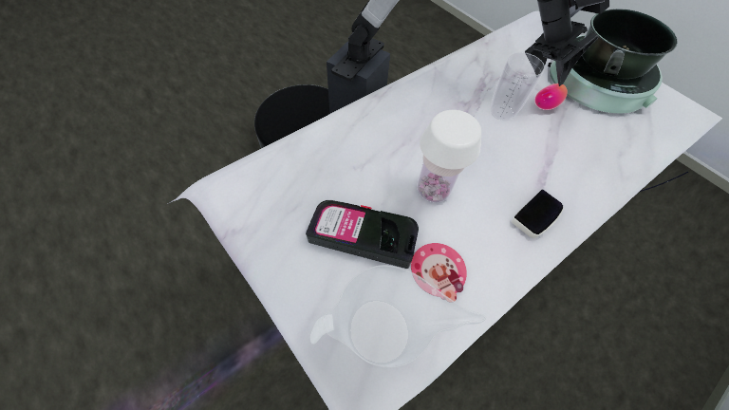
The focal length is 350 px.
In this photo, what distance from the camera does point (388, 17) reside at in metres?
2.405

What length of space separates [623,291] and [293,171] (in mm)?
1444

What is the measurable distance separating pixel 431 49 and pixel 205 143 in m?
1.470

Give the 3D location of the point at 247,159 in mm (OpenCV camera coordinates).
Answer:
(-282, -108, 851)

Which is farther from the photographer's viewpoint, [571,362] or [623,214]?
[623,214]

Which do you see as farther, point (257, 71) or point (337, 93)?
point (257, 71)

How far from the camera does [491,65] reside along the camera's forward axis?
3.487 ft

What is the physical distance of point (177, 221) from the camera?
154.8 cm

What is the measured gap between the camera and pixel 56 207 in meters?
1.563

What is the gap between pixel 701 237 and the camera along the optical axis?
1600 millimetres

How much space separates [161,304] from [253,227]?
88.1cm

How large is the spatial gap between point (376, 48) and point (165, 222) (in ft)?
3.793

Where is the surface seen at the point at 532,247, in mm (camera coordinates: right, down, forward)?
(357, 90, 754)

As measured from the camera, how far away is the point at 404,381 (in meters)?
0.612

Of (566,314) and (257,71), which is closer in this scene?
(566,314)

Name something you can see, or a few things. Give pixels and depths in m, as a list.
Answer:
- measuring cup (519,76): 0.814 m
- white bowl (454,145): 0.621 m
- translucent plastic measuring jug (398,304): 0.668 m
- black case (393,245): 0.724 m
- black saucepan (651,33): 0.965 m

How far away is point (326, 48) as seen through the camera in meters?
2.206

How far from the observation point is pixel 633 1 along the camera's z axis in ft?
5.369
